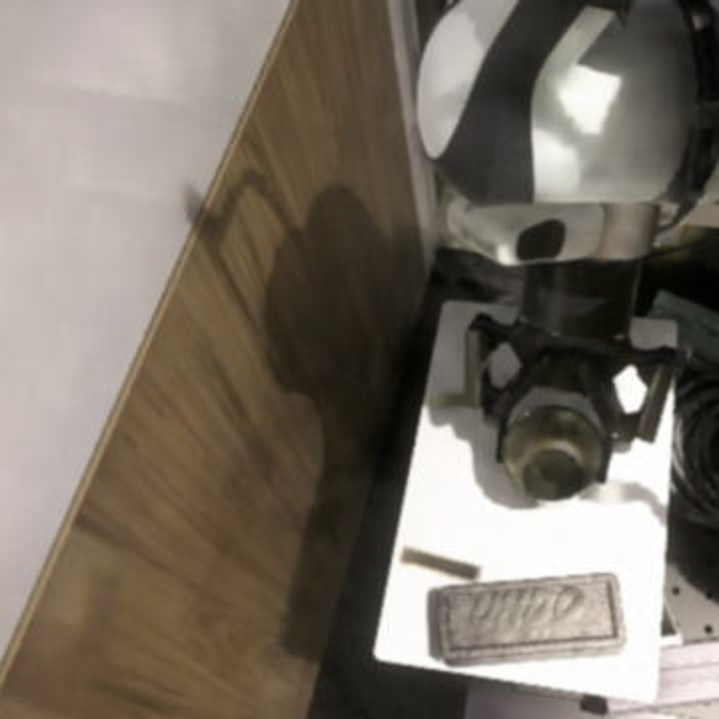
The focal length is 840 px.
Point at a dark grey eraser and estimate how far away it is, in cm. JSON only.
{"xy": [586, 630], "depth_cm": 57.2}
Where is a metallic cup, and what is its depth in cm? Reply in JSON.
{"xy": [564, 466], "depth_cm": 65.0}
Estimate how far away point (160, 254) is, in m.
0.618
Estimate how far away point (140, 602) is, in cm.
68.9
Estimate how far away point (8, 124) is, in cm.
44.0
